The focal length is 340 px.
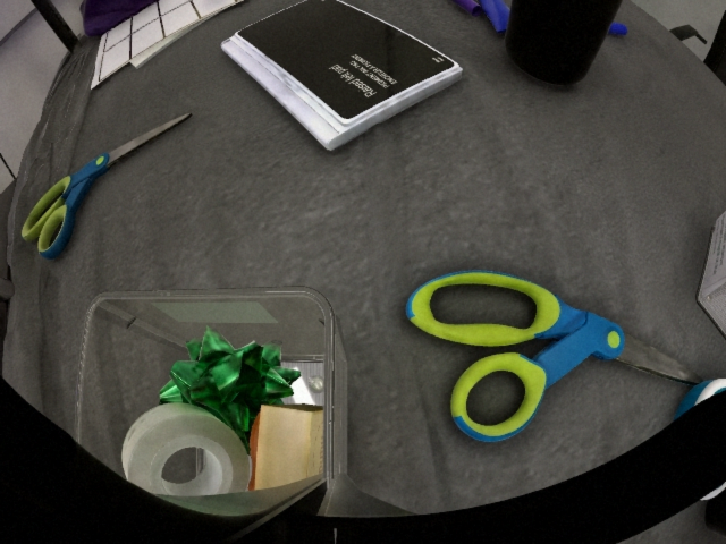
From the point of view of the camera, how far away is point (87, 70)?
31.7cm

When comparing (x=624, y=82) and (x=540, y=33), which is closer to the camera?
(x=540, y=33)

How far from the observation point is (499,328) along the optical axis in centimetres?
15.3

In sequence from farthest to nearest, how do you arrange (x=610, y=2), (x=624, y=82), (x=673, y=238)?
1. (x=624, y=82)
2. (x=673, y=238)
3. (x=610, y=2)

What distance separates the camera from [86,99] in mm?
278

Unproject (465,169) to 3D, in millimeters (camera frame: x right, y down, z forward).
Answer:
(64, -64, 199)

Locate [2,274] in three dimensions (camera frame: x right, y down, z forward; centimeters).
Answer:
(-37.2, 0.3, 20.8)

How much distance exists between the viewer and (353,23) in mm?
240

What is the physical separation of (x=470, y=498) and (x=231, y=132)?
27.9 centimetres

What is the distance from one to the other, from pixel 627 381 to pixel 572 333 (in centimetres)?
5.4

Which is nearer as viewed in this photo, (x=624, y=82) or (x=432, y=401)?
(x=432, y=401)

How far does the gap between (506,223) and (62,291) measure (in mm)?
325

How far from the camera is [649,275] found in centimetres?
16.4

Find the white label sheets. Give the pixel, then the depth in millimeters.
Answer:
(126, 47), 311 millimeters

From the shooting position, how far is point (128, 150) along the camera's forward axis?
8.91 inches

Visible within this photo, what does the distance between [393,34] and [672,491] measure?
30.0 cm

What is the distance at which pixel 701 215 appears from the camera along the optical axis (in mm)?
174

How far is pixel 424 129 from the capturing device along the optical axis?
0.212 m
